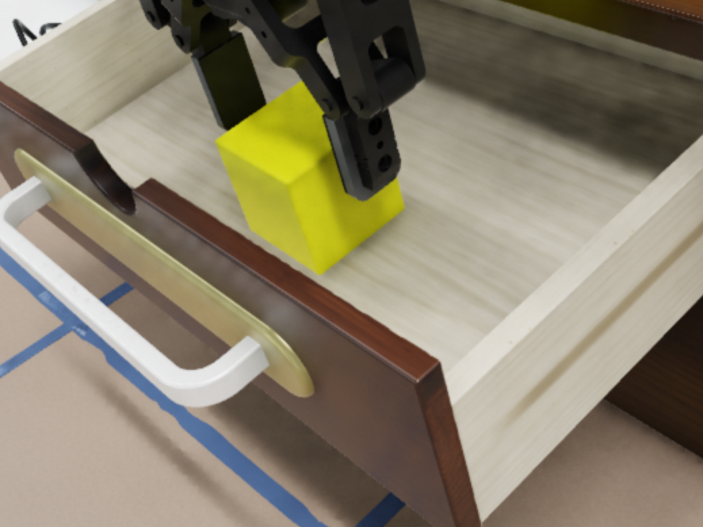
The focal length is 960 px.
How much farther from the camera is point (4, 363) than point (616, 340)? Around 24.2 centimetres, I think.
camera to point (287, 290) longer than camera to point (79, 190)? No.
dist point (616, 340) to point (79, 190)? It comes to 21.7 centimetres.
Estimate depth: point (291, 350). Looks like 30.3 centimetres.
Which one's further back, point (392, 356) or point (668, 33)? Point (668, 33) is further away.
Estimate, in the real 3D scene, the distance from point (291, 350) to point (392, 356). Somewhere around 6.1 centimetres.
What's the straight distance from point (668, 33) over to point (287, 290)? Just about 15.2 centimetres.
